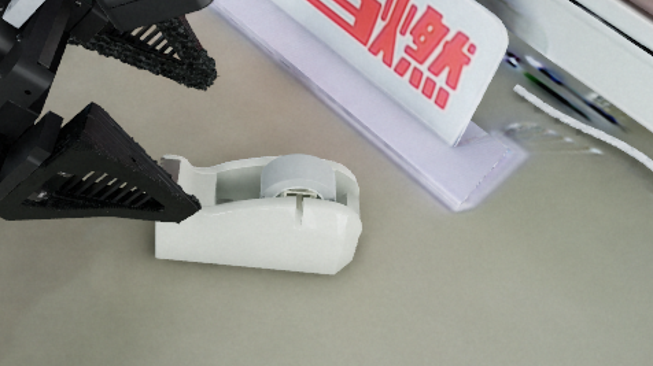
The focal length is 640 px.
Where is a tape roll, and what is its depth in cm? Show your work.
Position in the image: (286, 165)
Opposite edges: (260, 175), (334, 178)
Size in the image = √((334 - 260)² + (178 - 175)²) = 74 px
True size ≈ 4.2 cm
Distance = focal length · true size / size in the image = 640 · 4.2 / 74 = 36.3 cm
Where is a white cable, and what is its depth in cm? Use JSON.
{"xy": [568, 119], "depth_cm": 51.1}
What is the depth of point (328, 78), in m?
0.484
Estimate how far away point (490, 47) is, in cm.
40.0
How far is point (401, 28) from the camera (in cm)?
44.3
